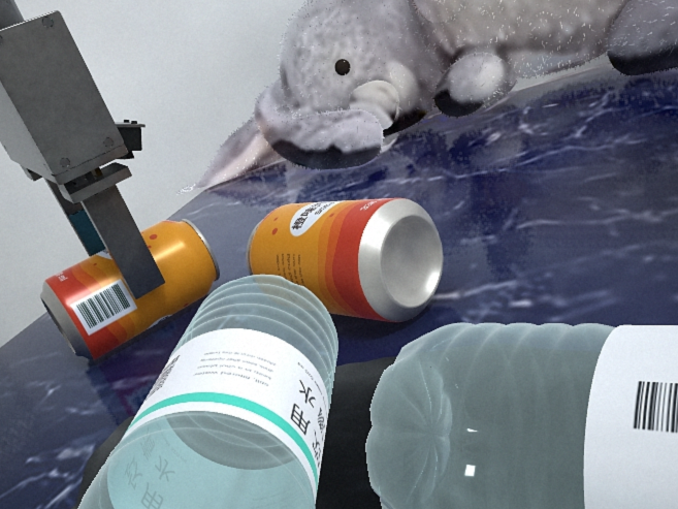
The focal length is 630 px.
Compute the depth of point (x=32, y=120) in camera coordinates. I need it in centimeters. Answer in a sentence. Answer: From the viewpoint of this photo, point (x=32, y=120) is 33.9 centimeters away.
I'd like to know how much farther point (x=580, y=6) is than point (x=305, y=367) from where the camera is. I need it in centimeters. Answer in a sentence. Answer: Measured from the camera, point (x=580, y=6) sits behind point (x=305, y=367) by 41.3 centimeters.
Which one is less deep in the scene, the grey plush bunny @ (x=353, y=98) or the orange soda can @ (x=406, y=254)? Answer in a sentence. Answer: Between the grey plush bunny @ (x=353, y=98) and the orange soda can @ (x=406, y=254), the one that comes first in depth is the orange soda can.
how far away is point (x=243, y=352) from the camera in this shot
I need it in centimeters. Tell me briefly. Answer: The distance between the lens and point (x=243, y=352) is 20.6 centimeters.
What distance is point (x=537, y=59) from the camera at? I need it in centimeters. Tell me briefly. Answer: The depth of point (x=537, y=59) is 69.1 centimeters.
